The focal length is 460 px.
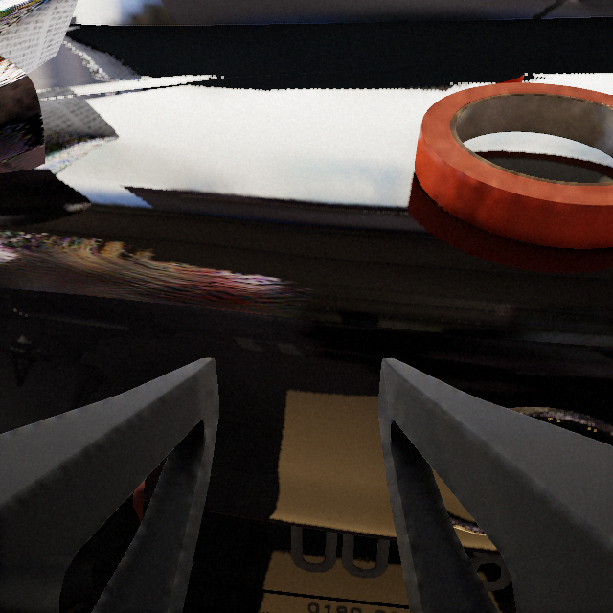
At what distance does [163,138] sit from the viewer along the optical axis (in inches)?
8.87

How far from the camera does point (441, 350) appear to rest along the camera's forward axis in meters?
0.145

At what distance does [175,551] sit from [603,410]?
5.50 inches

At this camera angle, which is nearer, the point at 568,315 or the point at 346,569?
the point at 568,315

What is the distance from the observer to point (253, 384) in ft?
0.546

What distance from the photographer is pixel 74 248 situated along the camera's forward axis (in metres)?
0.164

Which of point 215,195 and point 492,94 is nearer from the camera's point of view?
point 215,195

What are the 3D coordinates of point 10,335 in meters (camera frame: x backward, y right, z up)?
(-0.179, -0.116, -0.011)

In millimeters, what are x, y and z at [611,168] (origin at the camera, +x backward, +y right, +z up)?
(-196, 131, 59)

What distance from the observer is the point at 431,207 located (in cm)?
17.3

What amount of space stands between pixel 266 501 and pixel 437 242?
139 millimetres

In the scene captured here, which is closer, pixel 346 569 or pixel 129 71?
pixel 346 569

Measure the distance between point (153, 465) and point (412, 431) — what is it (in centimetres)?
3.9

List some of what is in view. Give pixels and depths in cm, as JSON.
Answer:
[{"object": "orange tape roll", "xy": [541, 222], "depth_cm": 15.0}]

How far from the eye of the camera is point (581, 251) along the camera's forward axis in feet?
0.504

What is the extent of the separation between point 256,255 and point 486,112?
0.419 ft

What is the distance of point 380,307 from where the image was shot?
147 millimetres

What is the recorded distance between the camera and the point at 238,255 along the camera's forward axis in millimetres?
157
